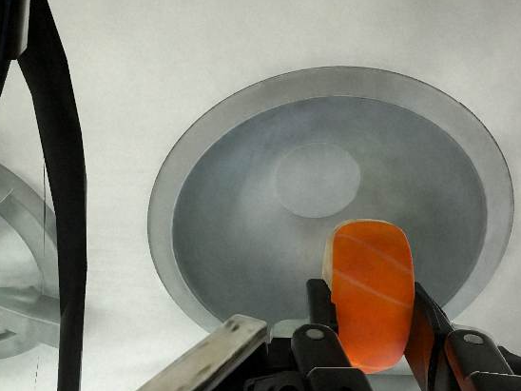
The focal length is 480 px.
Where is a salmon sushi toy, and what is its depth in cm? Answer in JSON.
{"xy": [365, 277], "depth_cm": 14.6}
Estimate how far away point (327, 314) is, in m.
0.141
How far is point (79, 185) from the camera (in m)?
0.078
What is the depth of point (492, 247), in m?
0.222
